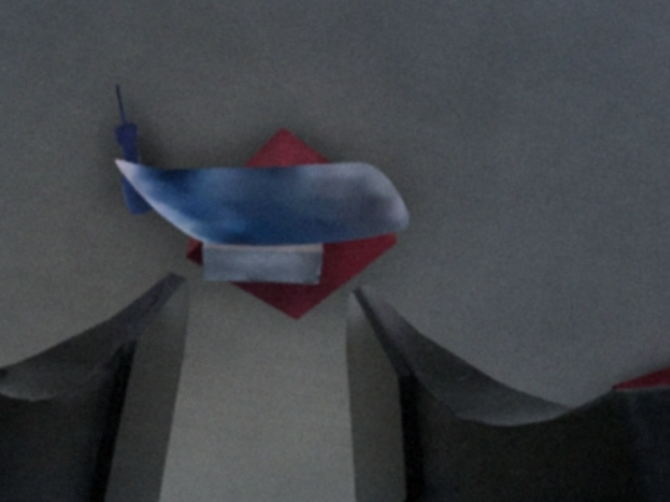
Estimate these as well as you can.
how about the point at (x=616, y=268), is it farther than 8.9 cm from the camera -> yes
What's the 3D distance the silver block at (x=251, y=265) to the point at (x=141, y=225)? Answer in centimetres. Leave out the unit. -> 4.1
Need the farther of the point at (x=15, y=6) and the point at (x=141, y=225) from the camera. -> point at (x=141, y=225)
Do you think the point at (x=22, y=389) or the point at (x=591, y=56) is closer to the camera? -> point at (x=22, y=389)
